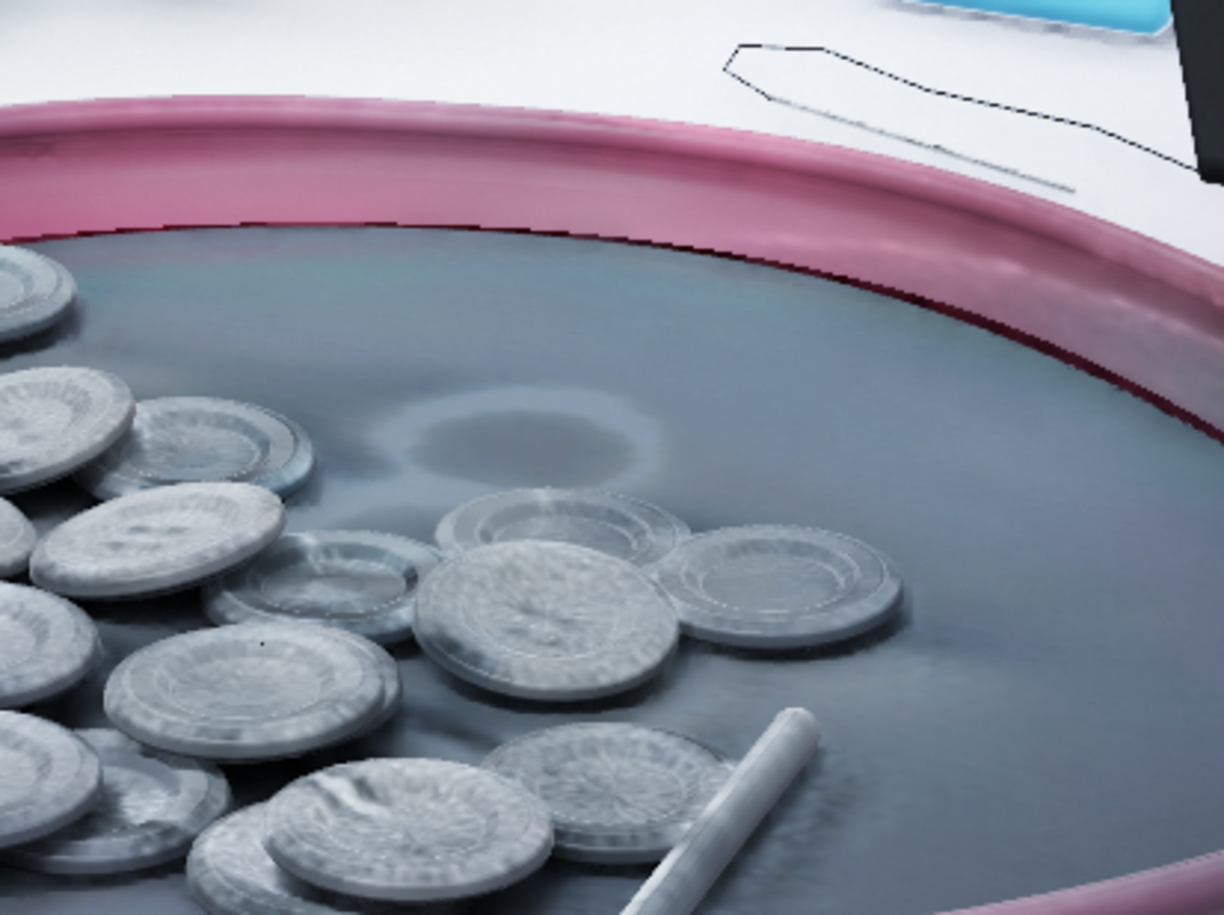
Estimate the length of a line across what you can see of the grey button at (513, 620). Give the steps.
True span ≈ 2.5 cm
Edges: (411, 620), (677, 620)
Span in the image = 677 - 411 = 266 px
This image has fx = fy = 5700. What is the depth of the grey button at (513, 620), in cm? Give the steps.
Depth = focal length · true span / span in the image = 5700 · 2.5 / 266 = 53.6 cm
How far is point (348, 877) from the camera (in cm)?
47.5
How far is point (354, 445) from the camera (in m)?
0.576
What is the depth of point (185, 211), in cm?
63.1
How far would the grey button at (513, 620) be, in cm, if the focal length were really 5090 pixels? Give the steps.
Depth = focal length · true span / span in the image = 5090 · 2.5 / 266 = 47.8 cm
